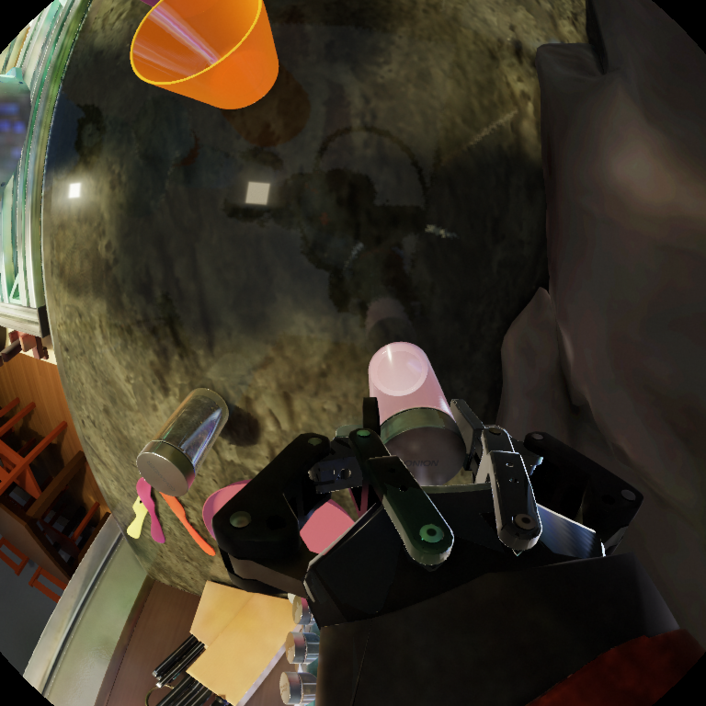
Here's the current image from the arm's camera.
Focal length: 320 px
**Need depth of the purple spoon at column 150, row 505 from the camera.**
32.6 cm

**From this vantage point, how far off is the wooden knife block at column 240, row 663?**
28.9 cm

**Need depth of the spot at pixel column 466, row 567 from the camera.**
6.1 cm

**What depth would a depth sensor at the camera report for the orange cup at column 197, row 45?**
12.2 cm

**Who's farther from the camera here, the spot at pixel column 681, row 447 or the rack jar at column 303, row 643?**
the rack jar at column 303, row 643

**Tell me the distance from the viewpoint to the clear jar at column 399, row 389.**
15.7 cm

**Roughly how far is the wooden knife block at column 240, row 663 from the purple spoon at column 150, row 505 in the actual scene?**
27.9 cm

